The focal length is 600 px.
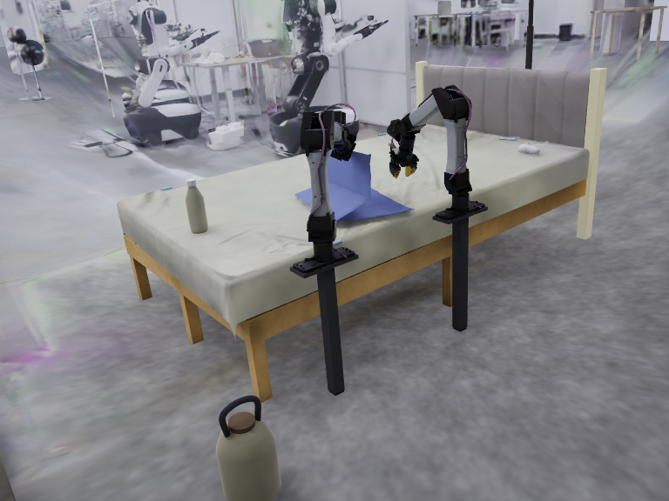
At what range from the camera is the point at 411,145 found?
2.332 m

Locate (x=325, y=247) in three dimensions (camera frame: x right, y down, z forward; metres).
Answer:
(-0.028, -0.009, 1.830)

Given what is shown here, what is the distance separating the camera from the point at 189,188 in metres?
2.171

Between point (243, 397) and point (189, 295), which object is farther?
point (189, 295)

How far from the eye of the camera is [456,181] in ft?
6.995

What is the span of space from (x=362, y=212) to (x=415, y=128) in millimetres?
381

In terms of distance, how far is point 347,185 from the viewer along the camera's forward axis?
238.0 centimetres

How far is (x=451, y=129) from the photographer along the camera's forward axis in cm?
208.4

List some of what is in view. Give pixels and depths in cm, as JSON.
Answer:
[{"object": "bottle", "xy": [193, 215], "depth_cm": 219.0}, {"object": "beige jug", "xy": [236, 458], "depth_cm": 152.9}, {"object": "brown jug lid", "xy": [234, 425], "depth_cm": 155.2}]

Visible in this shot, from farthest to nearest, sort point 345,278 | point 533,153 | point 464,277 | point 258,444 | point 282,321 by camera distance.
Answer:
1. point 533,153
2. point 464,277
3. point 345,278
4. point 282,321
5. point 258,444

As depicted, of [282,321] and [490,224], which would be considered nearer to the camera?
[282,321]

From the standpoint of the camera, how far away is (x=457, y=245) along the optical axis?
7.341 ft

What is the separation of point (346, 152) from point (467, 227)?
530 mm

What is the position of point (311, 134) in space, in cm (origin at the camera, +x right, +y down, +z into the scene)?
(-6.8, -34.3, 175.6)

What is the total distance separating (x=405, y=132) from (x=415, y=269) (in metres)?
0.532

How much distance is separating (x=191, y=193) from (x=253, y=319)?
0.562 meters

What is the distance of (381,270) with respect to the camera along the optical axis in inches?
87.68

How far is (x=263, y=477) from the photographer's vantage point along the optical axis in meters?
1.565
